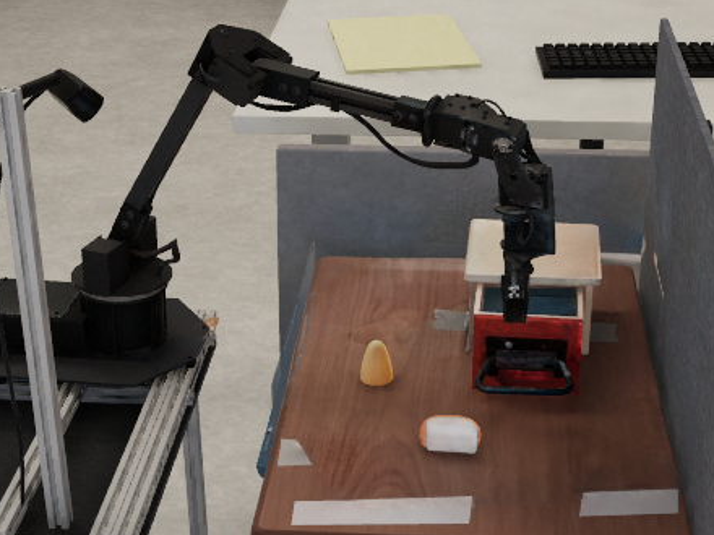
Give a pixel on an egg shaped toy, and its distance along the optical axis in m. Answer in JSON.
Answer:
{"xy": [377, 359], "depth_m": 1.507}

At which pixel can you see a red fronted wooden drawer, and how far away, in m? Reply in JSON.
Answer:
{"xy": [534, 346], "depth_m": 1.474}

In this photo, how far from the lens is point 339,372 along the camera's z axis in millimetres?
1544

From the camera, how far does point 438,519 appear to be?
4.272ft

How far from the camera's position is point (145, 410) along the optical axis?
1.45 m

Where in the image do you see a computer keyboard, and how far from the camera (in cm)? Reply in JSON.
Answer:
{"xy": [620, 54], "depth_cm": 222.8}

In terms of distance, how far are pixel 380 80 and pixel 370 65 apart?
5.1 cm

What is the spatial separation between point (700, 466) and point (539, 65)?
3.521 feet

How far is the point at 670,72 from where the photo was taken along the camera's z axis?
1538 millimetres

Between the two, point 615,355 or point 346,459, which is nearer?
point 346,459

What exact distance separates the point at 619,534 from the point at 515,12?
140.6 centimetres

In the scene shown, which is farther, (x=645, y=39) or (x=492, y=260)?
(x=645, y=39)

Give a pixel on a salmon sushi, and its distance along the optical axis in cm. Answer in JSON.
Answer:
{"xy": [456, 427], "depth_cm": 138.6}

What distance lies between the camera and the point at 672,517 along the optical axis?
1.30m

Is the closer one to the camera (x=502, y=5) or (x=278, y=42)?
(x=278, y=42)

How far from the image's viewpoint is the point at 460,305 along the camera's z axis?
66.08 inches

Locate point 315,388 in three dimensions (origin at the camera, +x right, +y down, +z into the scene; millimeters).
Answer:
(-43, 127, 1514)

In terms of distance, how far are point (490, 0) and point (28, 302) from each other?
1520 millimetres

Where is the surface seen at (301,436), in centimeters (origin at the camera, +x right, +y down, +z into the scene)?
(-5.5, 16.8, 143.0)

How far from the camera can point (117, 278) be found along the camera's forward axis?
148.2 centimetres

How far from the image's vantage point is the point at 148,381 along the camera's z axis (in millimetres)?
1542
